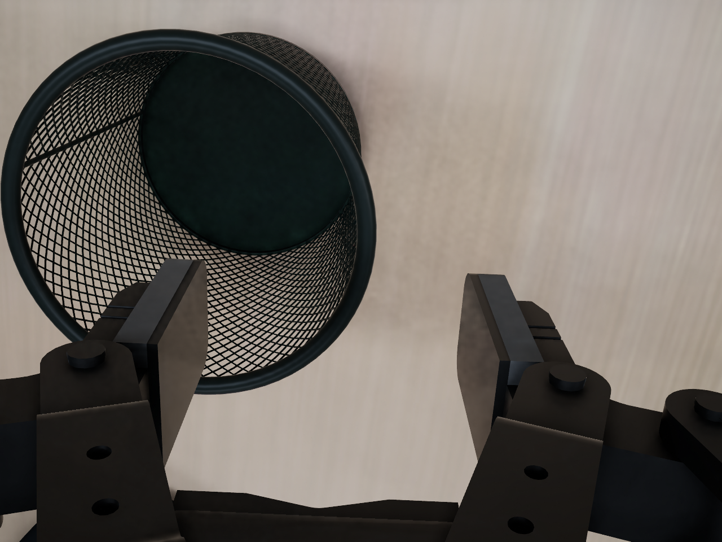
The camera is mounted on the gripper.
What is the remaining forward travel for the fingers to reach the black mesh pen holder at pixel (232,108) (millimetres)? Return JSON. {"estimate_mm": 148}
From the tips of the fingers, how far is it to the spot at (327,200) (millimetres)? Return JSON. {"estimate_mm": 146}
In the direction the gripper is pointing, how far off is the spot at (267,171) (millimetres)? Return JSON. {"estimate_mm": 147}
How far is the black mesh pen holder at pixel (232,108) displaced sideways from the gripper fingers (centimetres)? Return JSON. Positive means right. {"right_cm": -4.0}
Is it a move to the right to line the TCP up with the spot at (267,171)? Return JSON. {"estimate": false}
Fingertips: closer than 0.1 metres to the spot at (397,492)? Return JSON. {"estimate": false}
